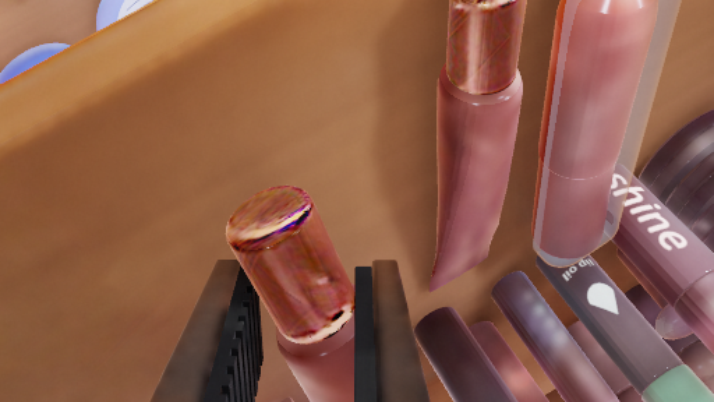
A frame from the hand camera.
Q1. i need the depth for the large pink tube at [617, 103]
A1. 175 mm

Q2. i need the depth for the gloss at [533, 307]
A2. 259 mm

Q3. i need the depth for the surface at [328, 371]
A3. 131 mm

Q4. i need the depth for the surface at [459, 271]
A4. 244 mm

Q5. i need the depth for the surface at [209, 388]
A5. 101 mm

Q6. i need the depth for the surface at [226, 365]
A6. 106 mm

